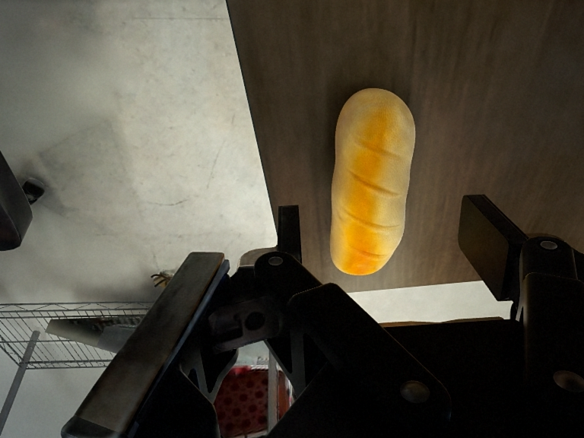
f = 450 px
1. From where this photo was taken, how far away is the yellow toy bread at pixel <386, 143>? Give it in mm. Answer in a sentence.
The depth of the yellow toy bread at pixel <386, 143> is 157 millimetres.
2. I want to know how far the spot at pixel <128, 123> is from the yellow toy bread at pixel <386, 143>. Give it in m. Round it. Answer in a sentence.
The distance separating the spot at pixel <128, 123> and the yellow toy bread at pixel <386, 143> is roughly 0.97 metres.
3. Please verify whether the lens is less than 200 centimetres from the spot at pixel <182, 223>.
Yes.
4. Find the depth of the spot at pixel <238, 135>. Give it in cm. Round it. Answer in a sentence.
The camera sees the spot at pixel <238, 135> at a depth of 105 centimetres.
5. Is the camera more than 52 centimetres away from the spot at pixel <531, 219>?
No.
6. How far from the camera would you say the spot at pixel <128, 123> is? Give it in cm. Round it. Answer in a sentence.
The spot at pixel <128, 123> has a depth from the camera of 102 centimetres.
